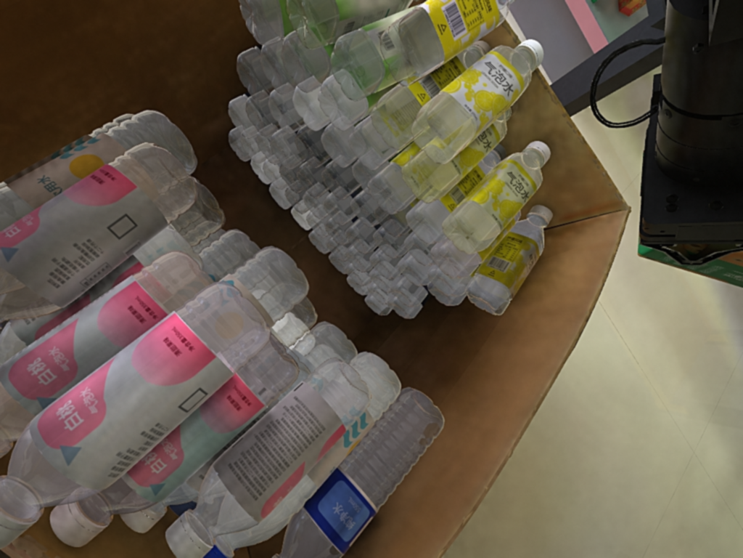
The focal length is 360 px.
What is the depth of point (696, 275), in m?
1.283
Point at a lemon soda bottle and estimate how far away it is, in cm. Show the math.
Position in the image: (527, 242)
Edge pixels: (479, 307), (544, 206)
Size in pixels = sqrt((544 - 479)^2 + (307 - 206)^2) = 120 px
True size ≈ 17.1 cm
Distance = focal length * true size / size in pixels = 360 * 17.1 / 120 = 51.3 cm
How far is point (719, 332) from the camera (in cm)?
130.2
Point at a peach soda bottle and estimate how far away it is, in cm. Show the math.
Position in the image: (239, 488)
Edge pixels: (240, 437), (291, 489)
Size in pixels = sqrt((291 - 240)^2 + (489 - 437)^2) = 73 px
True size ≈ 5.5 cm
Distance = focal length * true size / size in pixels = 360 * 5.5 / 73 = 27.1 cm
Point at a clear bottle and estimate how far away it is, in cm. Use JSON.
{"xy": [426, 49], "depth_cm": 32.8}
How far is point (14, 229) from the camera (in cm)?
22.3
